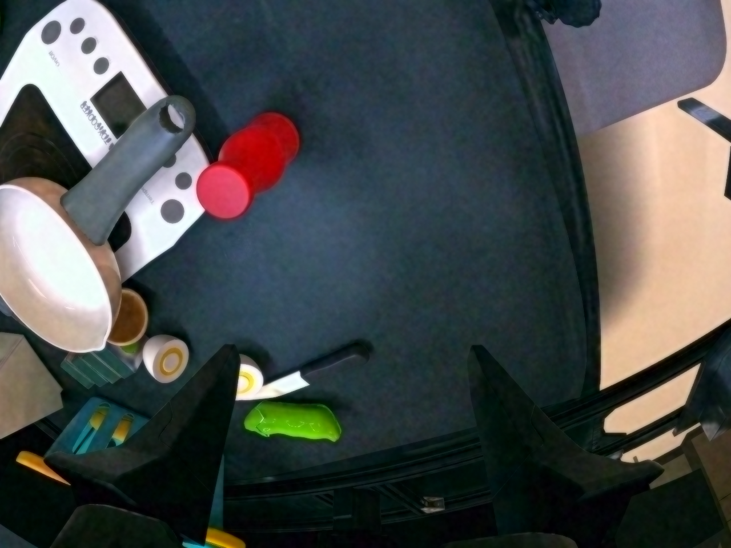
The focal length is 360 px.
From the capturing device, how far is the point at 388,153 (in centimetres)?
18.3

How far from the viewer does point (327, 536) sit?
348mm

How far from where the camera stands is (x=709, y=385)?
289 mm

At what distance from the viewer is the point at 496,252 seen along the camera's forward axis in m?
0.217

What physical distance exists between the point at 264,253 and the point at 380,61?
0.130 m

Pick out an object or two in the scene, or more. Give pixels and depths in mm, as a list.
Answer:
- red container (251, 154): 128 mm
- toy knife (336, 360): 256 mm
- green long vegetable (284, 414): 283 mm
- toy frying pan (56, 243): 169 mm

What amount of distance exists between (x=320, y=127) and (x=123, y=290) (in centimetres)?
18.6

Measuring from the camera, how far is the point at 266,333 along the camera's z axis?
0.258 metres

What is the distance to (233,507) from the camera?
1.700 feet

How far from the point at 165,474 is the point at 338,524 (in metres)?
0.367

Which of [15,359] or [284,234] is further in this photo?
[15,359]

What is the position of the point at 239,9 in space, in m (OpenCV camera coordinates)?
(-0.062, -0.129, 0.137)

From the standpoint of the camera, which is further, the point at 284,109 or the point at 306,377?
the point at 306,377

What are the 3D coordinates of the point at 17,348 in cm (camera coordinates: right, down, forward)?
(-37.8, 8.1, 26.1)

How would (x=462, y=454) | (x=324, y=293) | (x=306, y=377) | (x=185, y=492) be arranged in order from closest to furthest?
1. (x=185, y=492)
2. (x=324, y=293)
3. (x=306, y=377)
4. (x=462, y=454)

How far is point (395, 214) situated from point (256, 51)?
117mm

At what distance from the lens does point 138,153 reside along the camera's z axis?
4.41 inches

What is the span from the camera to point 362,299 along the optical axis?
23.9 cm
